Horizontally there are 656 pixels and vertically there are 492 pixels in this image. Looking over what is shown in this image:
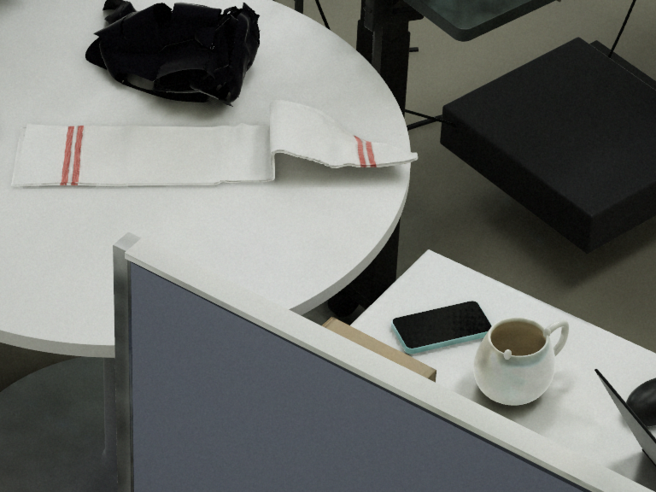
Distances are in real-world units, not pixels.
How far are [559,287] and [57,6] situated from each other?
3.883 ft

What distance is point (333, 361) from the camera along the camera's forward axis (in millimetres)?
3380

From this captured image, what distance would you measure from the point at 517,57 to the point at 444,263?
1665mm

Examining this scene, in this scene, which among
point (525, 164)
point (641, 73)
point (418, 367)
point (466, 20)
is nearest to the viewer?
point (418, 367)

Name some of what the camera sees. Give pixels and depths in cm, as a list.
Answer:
- phone (457, 319): 422.9 cm
- cream mug (515, 375): 405.3 cm
- white towel (73, 151): 448.9 cm

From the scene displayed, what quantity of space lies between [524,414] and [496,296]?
0.815 ft

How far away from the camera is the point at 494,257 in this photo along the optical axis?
17.941 ft

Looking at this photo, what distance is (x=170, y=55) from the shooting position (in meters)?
4.612

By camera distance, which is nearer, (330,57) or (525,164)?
(330,57)

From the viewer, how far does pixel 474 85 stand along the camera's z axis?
230.73 inches

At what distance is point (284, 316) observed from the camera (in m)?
3.424

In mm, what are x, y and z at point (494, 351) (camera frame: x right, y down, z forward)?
(234, 148, 4053)

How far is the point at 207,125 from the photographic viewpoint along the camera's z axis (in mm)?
4558

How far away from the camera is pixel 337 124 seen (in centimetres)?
454.8

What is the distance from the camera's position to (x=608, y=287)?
17.771 ft

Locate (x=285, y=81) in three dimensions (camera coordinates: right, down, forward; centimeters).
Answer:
(-6.8, -26.5, 465.0)

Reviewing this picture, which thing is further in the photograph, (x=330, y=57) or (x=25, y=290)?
(x=330, y=57)

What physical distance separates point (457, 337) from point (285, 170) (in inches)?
17.96
